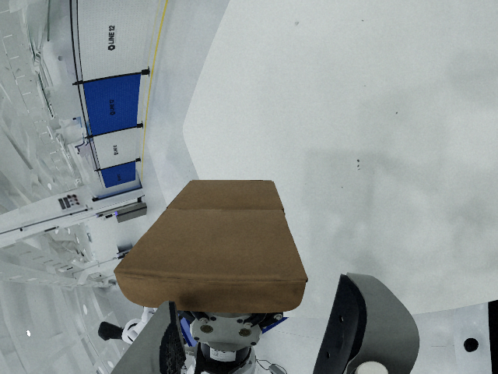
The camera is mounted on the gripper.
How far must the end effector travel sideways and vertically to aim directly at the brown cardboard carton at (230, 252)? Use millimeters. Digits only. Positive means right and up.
(-10, 18)
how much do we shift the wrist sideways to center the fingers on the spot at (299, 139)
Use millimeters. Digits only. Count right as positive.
71
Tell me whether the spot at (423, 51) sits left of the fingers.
no
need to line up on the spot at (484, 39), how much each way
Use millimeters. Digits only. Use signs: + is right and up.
(200, 163)
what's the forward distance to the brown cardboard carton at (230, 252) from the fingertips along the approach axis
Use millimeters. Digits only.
19
